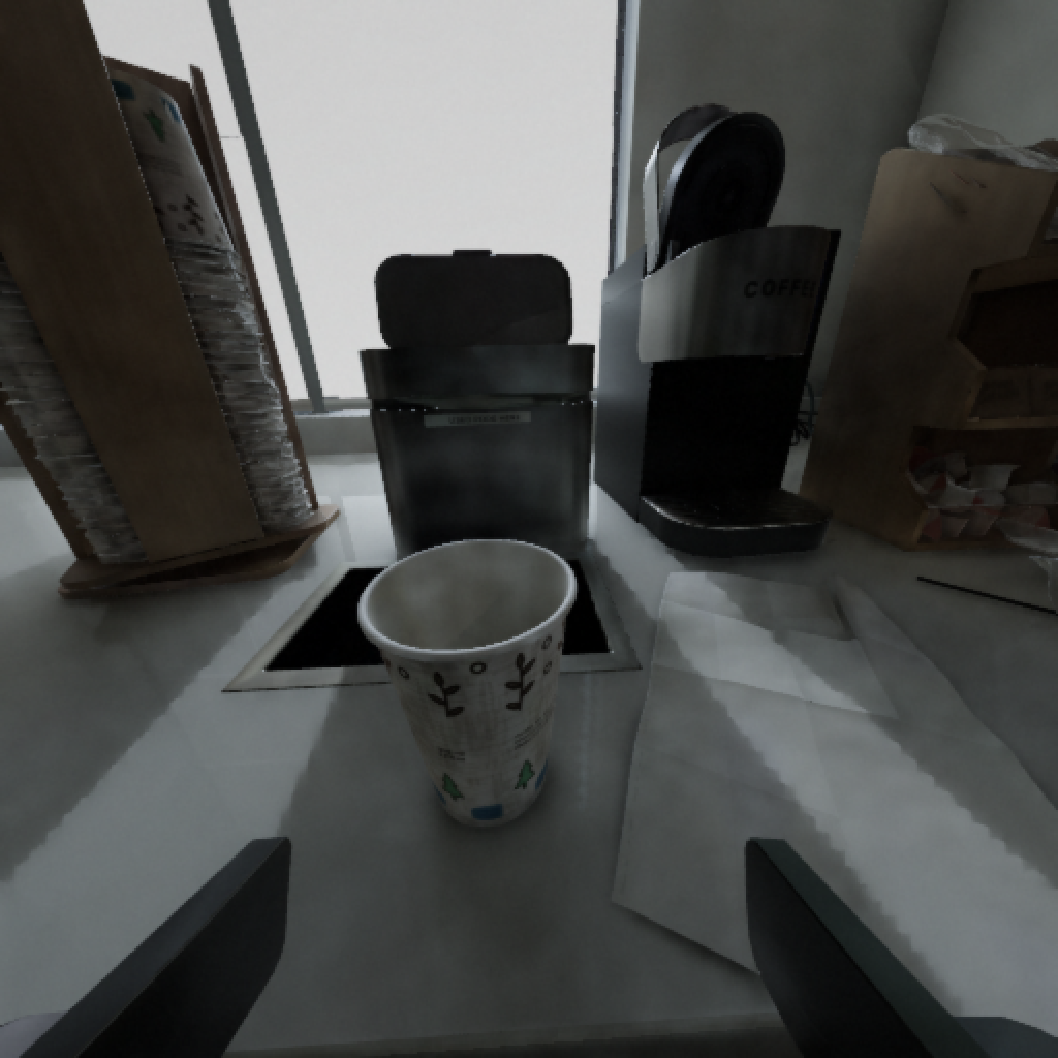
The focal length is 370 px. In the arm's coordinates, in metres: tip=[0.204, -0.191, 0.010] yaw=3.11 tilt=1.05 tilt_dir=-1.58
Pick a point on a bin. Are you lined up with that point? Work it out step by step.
Bin: pixel (511, 387)
Going straight down, the gripper lands at: (533, 1018)
Gap right in the image ≈ -0.013 m
Gap up in the image ≈ 0.345 m
Image right, in the arm's axes = (cos(yaw), sin(yaw)) = (cos(3.11), sin(3.11)) = (-1.000, 0.032)
Image up, in the arm's axes = (-sin(yaw), cos(yaw)) = (-0.032, -1.000)
Move = gap right · image right + gap up · image up = -0.013 · (-1.000, 0.032) + 0.345 · (-0.032, -1.000) = (0.002, -0.345) m
New position = tip + move = (0.204, -0.191) + (0.002, -0.345) = (0.206, -0.536) m
Length of the move = √(0.002² + (-0.345)²) = 0.345 m
Lined up (within 0.02 m)? 0.345 ≥ 0.02, so no
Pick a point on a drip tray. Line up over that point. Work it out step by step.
Drip tray: pixel (709, 538)
Going straight down, the gripper lands at: (533, 1018)
Gap right in the image ≈ 0.189 m
Gap up in the image ≈ 0.306 m
Image right, in the arm's axes = (cos(yaw), sin(yaw)) = (cos(3.11), sin(3.11)) = (-1.000, 0.032)
Image up, in the arm's axes = (-sin(yaw), cos(yaw)) = (-0.032, -1.000)
Move = gap right · image right + gap up · image up = 0.189 · (-1.000, 0.032) + 0.306 · (-0.032, -1.000) = (-0.199, -0.300) m
New position = tip + move = (0.204, -0.191) + (-0.199, -0.300) = (0.005, -0.491) m
Length of the move = √((-0.199)² + (-0.300)²) = 0.360 m
Lined up already (within 0.02 m)? 0.360 ≥ 0.02, so no
